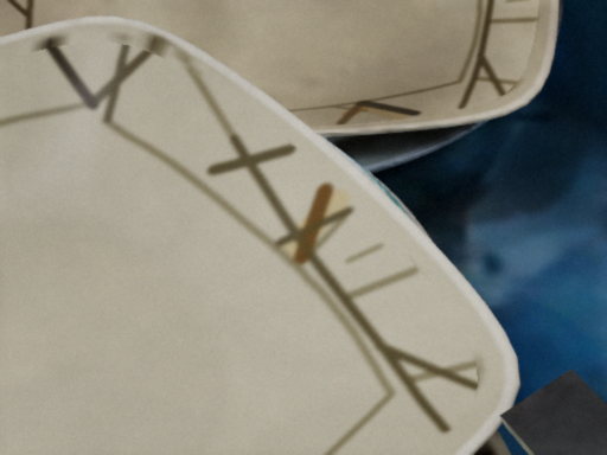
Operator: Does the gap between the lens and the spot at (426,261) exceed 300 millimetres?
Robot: yes
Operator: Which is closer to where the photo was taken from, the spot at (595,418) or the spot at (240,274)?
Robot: the spot at (595,418)
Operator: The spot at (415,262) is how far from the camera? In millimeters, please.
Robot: about 448 millimetres
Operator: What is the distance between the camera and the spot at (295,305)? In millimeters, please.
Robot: about 456 millimetres
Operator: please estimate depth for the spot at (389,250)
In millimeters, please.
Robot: about 453 millimetres
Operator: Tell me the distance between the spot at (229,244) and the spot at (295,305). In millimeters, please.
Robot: about 31 millimetres
